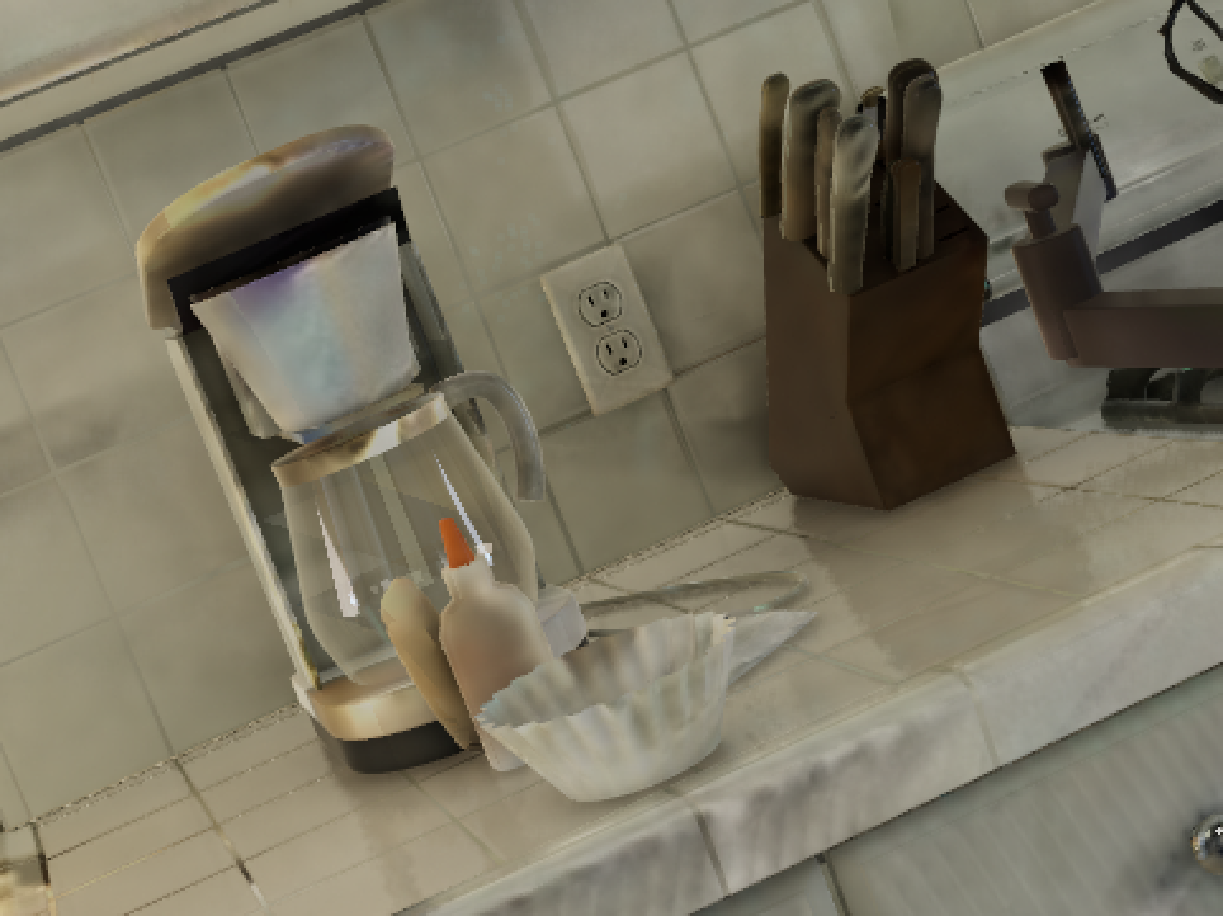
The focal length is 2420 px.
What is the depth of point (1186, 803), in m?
1.233
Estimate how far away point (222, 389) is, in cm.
156.5
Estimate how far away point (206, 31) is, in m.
1.471
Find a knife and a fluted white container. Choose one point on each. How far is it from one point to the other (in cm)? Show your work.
Knife: pixel (848, 280), depth ≈ 152.4 cm
Fluted white container: pixel (671, 691), depth ≈ 120.1 cm
Difference in the image plane ≈ 26.9 cm
Depth difference = 152.4 - 120.1 = 32.3 cm
Distance = sqrt(difference in the image plane^2 + depth difference^2) = sqrt(26.9^2 + 32.3^2) = 42.0 cm
